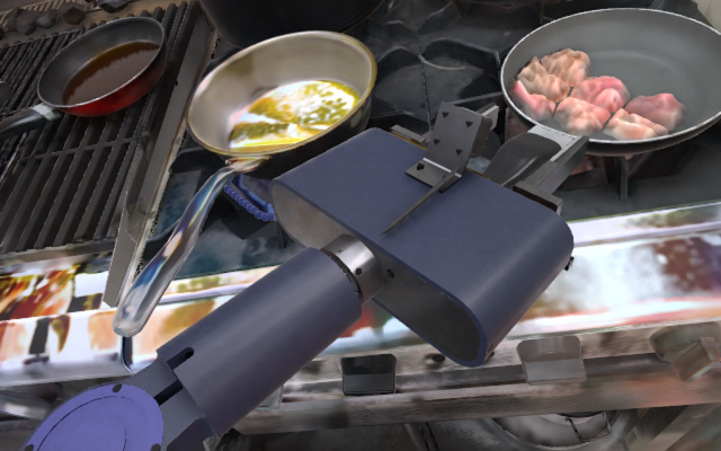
the red frying pan at 113,61 z distance from camera: 0.673 m
distance between the red frying pan at 113,61 and pixel 569,372: 0.705 m
point-to-point distance pixel 228,220–pixel 461,236: 0.323 m
nearest to cam (pixel 228,220|pixel 415,214): Pixel 415,214
farther from camera (pixel 718,339 vs pixel 357,6): Pixel 357,6
measured depth of pixel 80,363: 0.456 m
pixel 569,372 depth: 0.437 m
